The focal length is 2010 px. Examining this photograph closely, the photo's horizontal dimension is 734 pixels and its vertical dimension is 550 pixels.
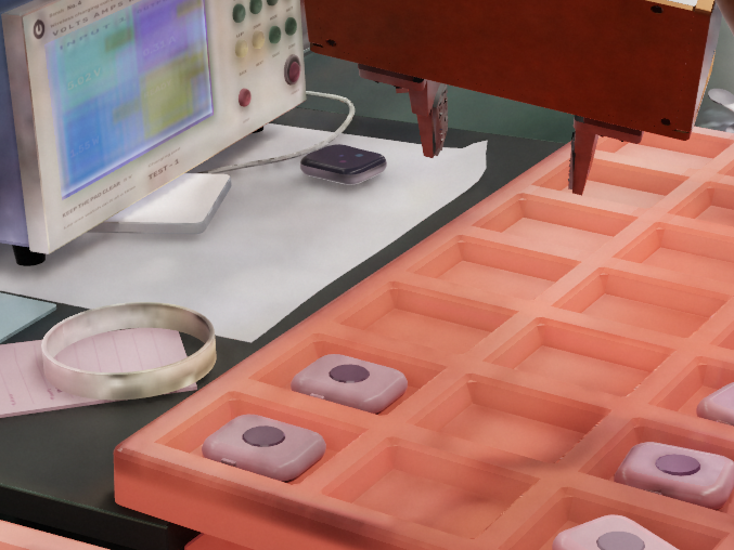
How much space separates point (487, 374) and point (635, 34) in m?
0.21

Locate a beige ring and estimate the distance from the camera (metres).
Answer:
(55, 342), 0.975 metres

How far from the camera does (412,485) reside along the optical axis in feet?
2.70

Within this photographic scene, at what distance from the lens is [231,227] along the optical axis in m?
1.14

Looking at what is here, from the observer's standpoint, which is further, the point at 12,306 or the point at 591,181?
the point at 591,181

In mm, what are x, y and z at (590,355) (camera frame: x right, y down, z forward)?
(103, 37, 935)

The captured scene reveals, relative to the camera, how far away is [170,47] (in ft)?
3.73

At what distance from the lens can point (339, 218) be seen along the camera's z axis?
3.748 ft

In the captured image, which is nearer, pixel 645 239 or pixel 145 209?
pixel 645 239

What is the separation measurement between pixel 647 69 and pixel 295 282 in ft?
1.14

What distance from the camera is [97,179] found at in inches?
42.81

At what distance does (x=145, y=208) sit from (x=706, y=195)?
31.3cm

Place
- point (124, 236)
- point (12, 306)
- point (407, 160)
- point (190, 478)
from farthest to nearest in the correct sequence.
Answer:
point (407, 160) → point (124, 236) → point (12, 306) → point (190, 478)

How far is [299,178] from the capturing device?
1.21 metres

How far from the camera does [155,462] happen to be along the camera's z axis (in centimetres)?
81.6

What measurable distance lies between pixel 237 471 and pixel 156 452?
0.124 feet

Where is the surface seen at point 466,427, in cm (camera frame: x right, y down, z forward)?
(4.3, 6.6, 87.0)

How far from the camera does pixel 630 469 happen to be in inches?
32.09
